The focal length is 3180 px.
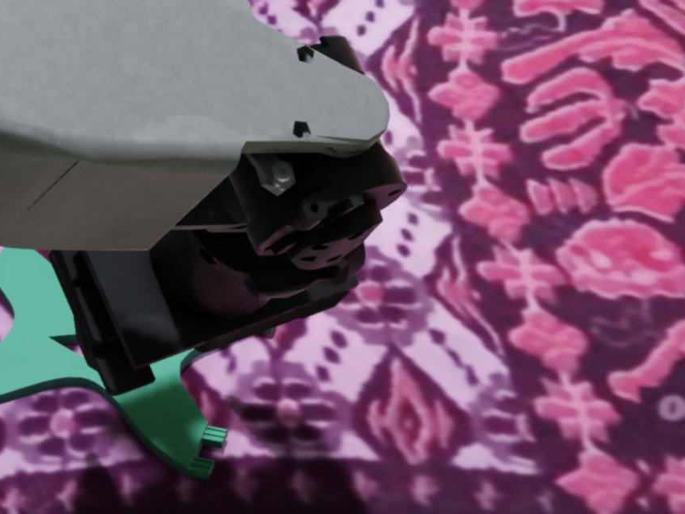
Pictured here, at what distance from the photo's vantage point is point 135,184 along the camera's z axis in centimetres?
111.0

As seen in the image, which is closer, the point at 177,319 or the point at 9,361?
the point at 177,319

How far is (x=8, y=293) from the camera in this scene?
4.813ft

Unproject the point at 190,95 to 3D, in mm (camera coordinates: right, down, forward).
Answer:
(-53, -56, 1110)

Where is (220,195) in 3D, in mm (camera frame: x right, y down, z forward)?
(-46, -23, 1197)

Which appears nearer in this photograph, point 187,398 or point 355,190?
point 355,190

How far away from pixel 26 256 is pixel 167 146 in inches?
15.73

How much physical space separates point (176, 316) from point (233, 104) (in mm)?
175

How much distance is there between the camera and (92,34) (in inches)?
43.35

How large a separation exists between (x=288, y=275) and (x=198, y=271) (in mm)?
42

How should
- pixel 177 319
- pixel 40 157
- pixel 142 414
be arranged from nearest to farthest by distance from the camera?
pixel 40 157
pixel 177 319
pixel 142 414

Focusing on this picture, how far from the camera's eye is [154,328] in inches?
49.86

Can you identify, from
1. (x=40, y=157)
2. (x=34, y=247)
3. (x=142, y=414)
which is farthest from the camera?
(x=142, y=414)

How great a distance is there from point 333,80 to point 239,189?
59mm

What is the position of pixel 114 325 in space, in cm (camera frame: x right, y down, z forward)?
(-9.1, 2.7, 126.7)

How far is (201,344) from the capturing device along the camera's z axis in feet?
4.178

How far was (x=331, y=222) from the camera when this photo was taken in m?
1.155

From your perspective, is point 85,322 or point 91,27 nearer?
point 91,27

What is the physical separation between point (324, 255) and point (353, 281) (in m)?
0.128

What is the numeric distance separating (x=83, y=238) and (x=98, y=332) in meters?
0.133

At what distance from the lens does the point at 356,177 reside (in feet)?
3.761

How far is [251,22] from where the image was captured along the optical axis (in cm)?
113.1

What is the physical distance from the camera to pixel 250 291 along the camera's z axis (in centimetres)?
121.8
